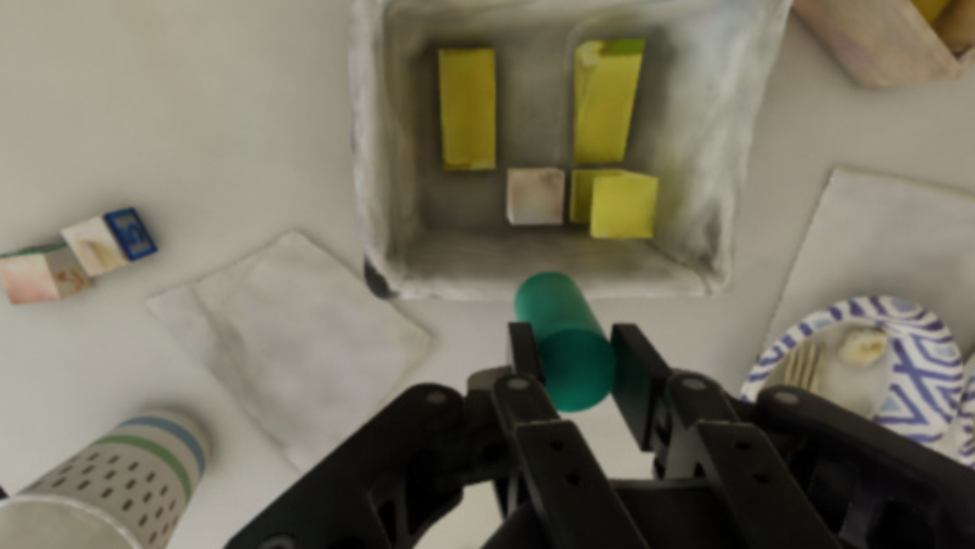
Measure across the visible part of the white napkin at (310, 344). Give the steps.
Actual size ≈ 13.1 cm
Opposite edges: (235, 263), (373, 412)
Size in pixels = √((373 - 235)² + (412 - 263)²) = 203 px
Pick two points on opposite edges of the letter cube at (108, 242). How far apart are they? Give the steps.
Actual size ≈ 2.9 cm
Opposite edges: (99, 216), (118, 267)
Size in pixels = √((118 - 99)² + (267 - 216)²) = 54 px
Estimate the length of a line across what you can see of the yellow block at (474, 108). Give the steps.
Actual size ≈ 2.9 cm
Opposite edges: (441, 108), (495, 108)
Size in pixels = 495 - 441 = 54 px
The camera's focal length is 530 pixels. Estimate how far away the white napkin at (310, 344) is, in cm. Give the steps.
Distance from the camera = focal length × actual size / size in pixels = 530 × 13.1 / 203 = 34.2 cm
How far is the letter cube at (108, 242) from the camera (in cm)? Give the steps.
Distance from the camera = focal length × actual size / size in pixels = 530 × 2.9 / 54 = 28.5 cm
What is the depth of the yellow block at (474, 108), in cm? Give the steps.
Distance from the camera = focal length × actual size / size in pixels = 530 × 2.9 / 54 = 28.5 cm
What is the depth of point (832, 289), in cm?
35.7
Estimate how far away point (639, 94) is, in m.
0.303
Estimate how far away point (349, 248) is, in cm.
33.3
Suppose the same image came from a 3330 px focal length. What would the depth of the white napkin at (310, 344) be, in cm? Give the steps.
Distance from the camera = focal length × actual size / size in pixels = 3330 × 13.1 / 203 = 214.9 cm
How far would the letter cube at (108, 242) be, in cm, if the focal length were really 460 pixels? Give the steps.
Distance from the camera = focal length × actual size / size in pixels = 460 × 2.9 / 54 = 24.7 cm
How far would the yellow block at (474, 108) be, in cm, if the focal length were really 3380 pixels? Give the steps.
Distance from the camera = focal length × actual size / size in pixels = 3380 × 2.9 / 54 = 181.5 cm
